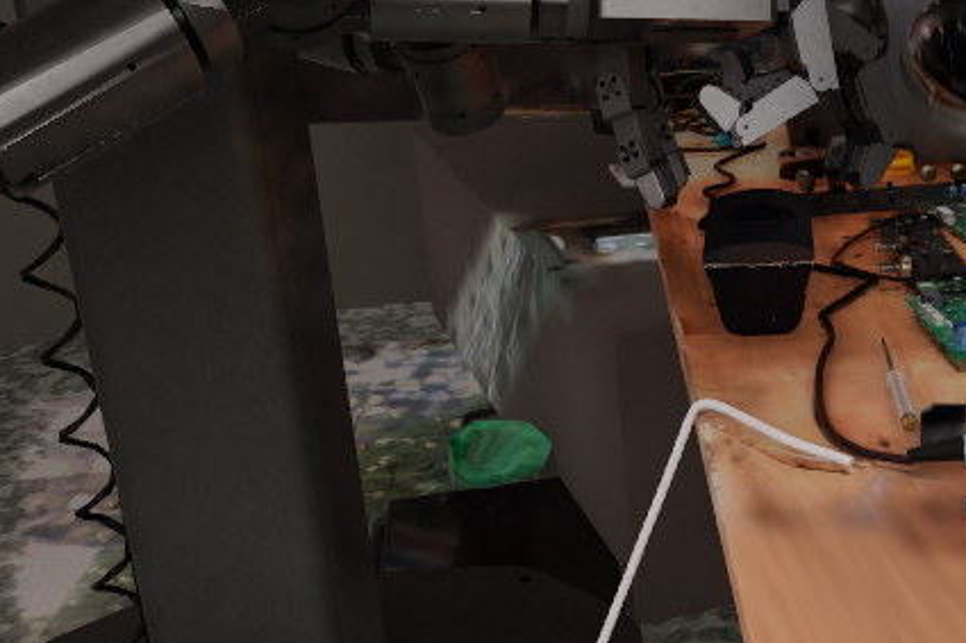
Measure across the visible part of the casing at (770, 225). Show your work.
Physical span: about 6.8 cm
Endpoints: (707, 228), (811, 224)
Apparent span = sqrt((811 - 707)^2 + (228 - 224)^2) = 104 px
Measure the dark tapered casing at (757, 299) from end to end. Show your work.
Physical span: about 5.7 cm
Endpoints: (716, 301), (806, 297)
Apparent span = sqrt((806 - 716)^2 + (301 - 297)^2) = 90 px
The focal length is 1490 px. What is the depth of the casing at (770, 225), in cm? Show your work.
Depth = focal length * physical span / apparent span = 1490 * 6.8 / 104 = 97.4 cm
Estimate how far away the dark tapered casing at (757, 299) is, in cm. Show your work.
Depth = focal length * physical span / apparent span = 1490 * 5.7 / 90 = 94.4 cm
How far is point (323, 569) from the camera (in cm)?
105.0
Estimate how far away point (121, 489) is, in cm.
102.5
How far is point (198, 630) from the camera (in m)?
1.062
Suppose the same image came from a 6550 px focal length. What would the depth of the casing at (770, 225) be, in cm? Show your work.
Depth = focal length * physical span / apparent span = 6550 * 6.8 / 104 = 428.3 cm
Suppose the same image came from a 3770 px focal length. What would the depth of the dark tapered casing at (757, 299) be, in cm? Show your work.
Depth = focal length * physical span / apparent span = 3770 * 5.7 / 90 = 238.8 cm
